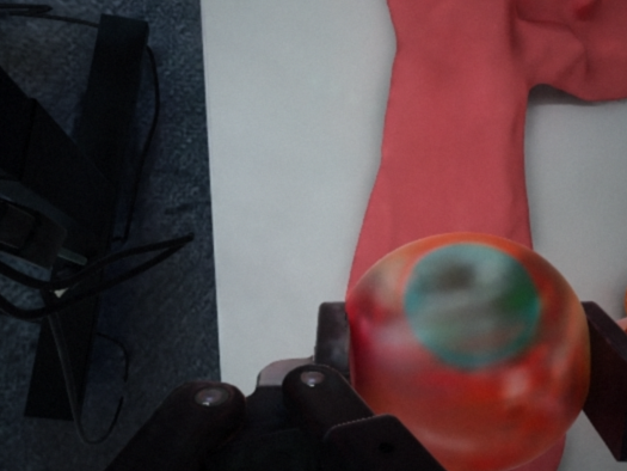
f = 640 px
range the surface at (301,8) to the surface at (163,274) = 0.754 m
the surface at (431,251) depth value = 0.152 m
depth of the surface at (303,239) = 0.313 m
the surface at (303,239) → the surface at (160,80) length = 0.831 m
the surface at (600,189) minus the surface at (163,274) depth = -0.688 m
